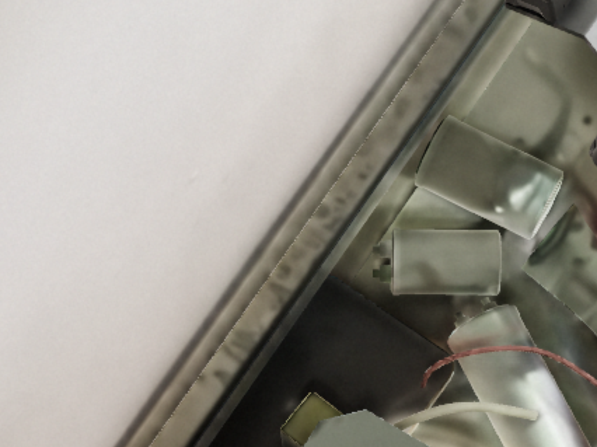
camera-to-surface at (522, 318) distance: 1.49 m
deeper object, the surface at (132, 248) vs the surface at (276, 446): The surface at (276, 446)
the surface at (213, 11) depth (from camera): 1.14 m
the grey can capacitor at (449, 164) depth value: 1.48 m
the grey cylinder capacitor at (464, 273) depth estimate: 1.47 m
